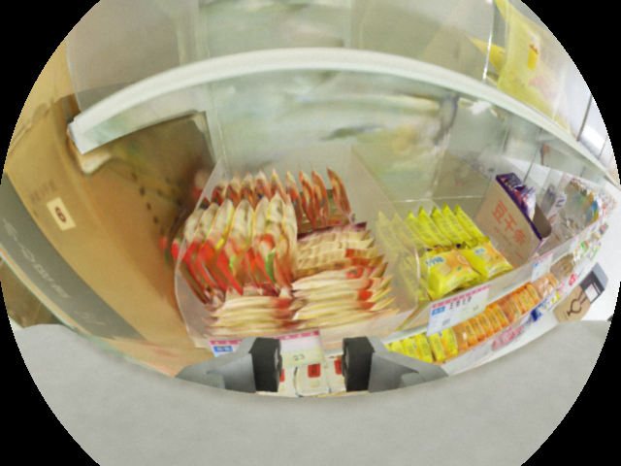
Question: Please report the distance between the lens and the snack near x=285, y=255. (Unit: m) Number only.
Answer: 0.227

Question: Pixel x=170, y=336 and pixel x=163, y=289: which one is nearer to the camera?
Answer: pixel x=163, y=289

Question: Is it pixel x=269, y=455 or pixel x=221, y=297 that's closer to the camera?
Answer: pixel x=269, y=455

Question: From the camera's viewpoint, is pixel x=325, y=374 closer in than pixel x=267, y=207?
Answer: no

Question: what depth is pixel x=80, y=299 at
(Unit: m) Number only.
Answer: 0.168

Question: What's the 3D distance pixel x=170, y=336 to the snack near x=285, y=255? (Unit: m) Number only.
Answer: 0.212

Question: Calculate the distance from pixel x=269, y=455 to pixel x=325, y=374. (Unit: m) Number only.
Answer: 0.454

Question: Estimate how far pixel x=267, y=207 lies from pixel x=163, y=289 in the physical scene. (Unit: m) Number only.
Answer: 0.144

